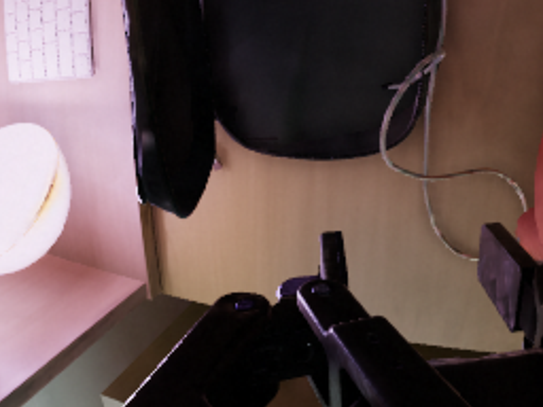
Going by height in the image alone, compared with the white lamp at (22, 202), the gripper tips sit lower.
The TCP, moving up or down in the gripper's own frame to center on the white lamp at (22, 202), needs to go 47 mm down.
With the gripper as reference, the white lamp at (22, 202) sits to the left.
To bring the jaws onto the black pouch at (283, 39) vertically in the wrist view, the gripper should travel 72 mm up.
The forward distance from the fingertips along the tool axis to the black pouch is 211 mm.
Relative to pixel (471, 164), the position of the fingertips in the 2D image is lower.
